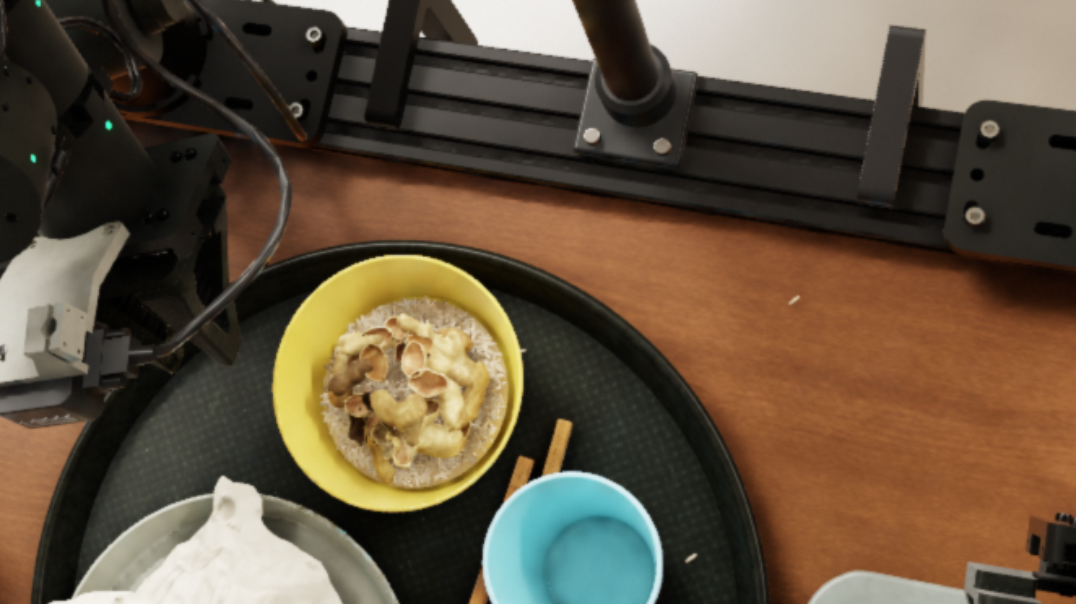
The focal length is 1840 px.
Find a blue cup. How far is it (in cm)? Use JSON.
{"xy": [563, 599], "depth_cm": 85.5}
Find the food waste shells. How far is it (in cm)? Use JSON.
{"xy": [402, 448], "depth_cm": 85.8}
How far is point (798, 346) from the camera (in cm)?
85.8
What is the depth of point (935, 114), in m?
0.848
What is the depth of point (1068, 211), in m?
0.808
